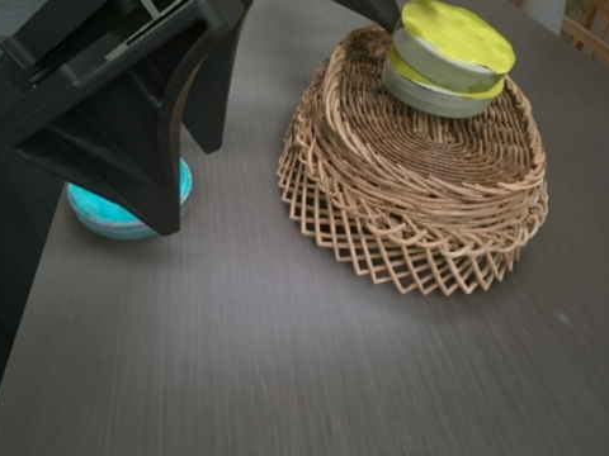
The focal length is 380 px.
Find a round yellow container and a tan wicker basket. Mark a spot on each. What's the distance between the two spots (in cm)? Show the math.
Round yellow container: pixel (462, 41), depth ≈ 27.7 cm
Tan wicker basket: pixel (426, 175), depth ≈ 24.3 cm
Gap across the image ≈ 11.1 cm
Depth gap = 27.7 - 24.3 = 3.4 cm
Total distance = √(gap across the image² + depth gap²) = √(11.1² + 3.4²) = 11.6 cm
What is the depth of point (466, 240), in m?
0.241
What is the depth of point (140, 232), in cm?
26.5
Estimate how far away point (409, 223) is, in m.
0.243
